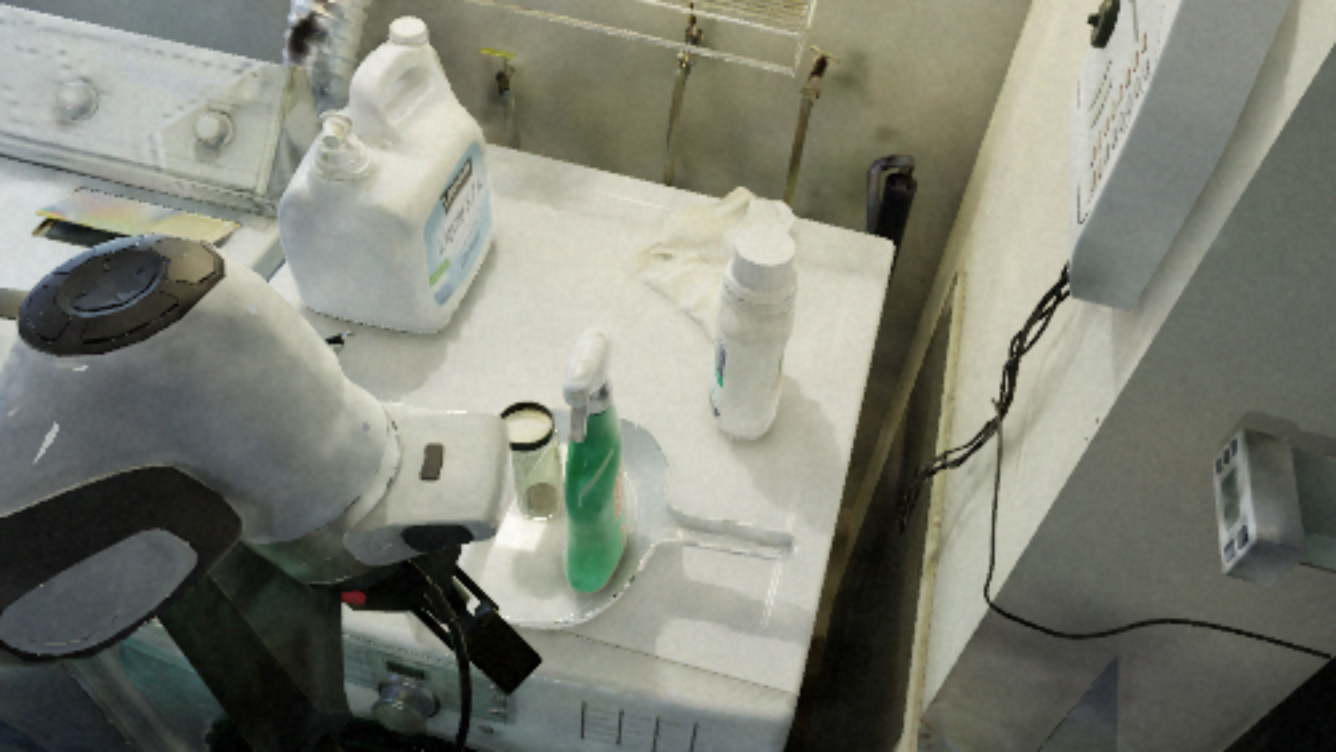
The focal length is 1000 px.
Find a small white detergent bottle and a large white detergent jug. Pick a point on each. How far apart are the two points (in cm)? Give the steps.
Small white detergent bottle: pixel (753, 374), depth ≈ 99.1 cm
Large white detergent jug: pixel (369, 273), depth ≈ 102.6 cm
Offset across the image ≈ 41.0 cm
Depth offset = 102.6 - 99.1 = 3.5 cm
Straight-line distance = √(offset across the image² + depth offset²) = √(41.0² + 3.5²) = 41.1 cm
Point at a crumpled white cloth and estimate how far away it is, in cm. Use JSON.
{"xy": [697, 225], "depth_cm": 123.5}
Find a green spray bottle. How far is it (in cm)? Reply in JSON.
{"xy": [596, 526], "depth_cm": 85.0}
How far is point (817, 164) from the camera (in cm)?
160.5
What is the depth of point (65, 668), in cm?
114.7
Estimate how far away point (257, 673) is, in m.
0.463
